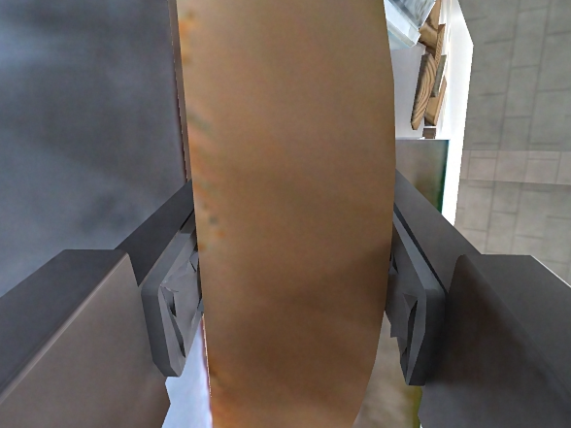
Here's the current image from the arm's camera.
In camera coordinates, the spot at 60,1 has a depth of 0.09 m.
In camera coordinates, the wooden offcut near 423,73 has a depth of 0.50 m.
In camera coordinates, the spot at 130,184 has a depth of 0.12 m.
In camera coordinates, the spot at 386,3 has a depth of 0.16 m.
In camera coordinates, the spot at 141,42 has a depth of 0.11 m.
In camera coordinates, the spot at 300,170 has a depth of 0.04 m.
